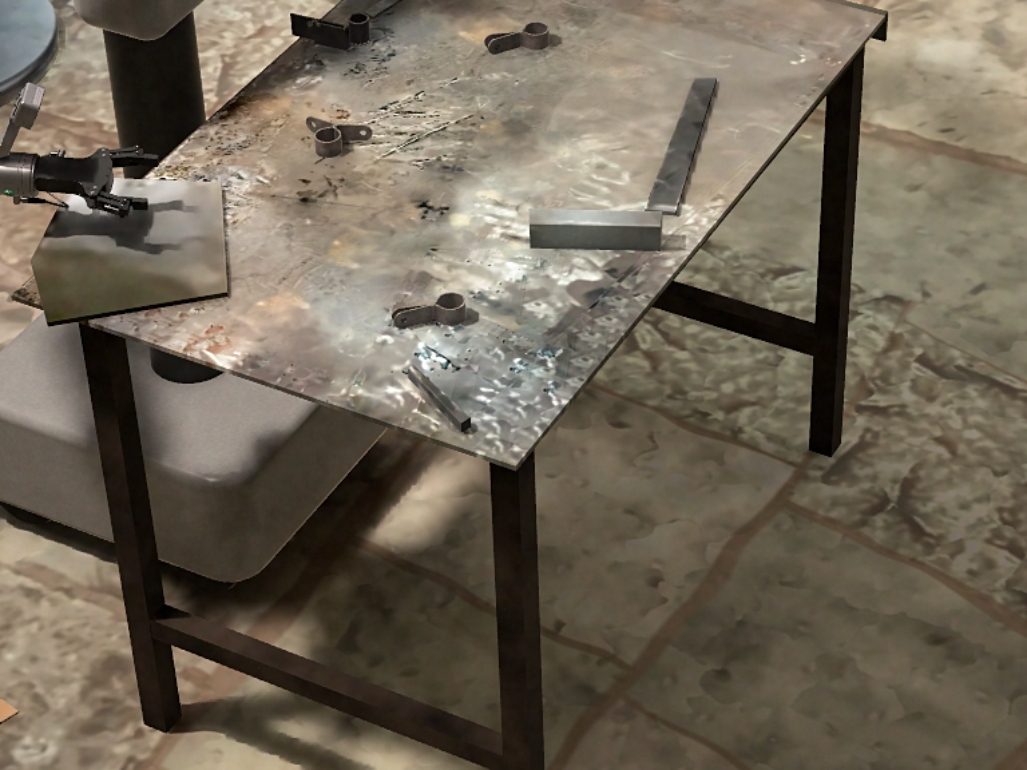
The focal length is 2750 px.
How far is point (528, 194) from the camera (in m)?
3.672
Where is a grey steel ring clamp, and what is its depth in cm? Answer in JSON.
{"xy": [535, 38], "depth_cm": 393.6}
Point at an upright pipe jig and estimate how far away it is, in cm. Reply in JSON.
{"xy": [316, 28], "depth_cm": 396.3}
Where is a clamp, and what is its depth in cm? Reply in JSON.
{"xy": [451, 310], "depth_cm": 344.0}
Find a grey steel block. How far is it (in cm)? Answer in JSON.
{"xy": [562, 225], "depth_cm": 354.9}
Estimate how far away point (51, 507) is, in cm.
426.5
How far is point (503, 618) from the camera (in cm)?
348.1
